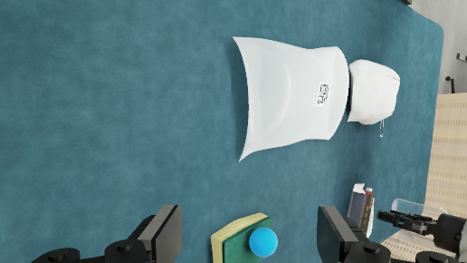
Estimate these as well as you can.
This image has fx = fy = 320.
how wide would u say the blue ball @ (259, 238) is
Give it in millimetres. About 45 millimetres across.
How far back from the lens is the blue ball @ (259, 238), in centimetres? I'd estimate 48.9 centimetres.
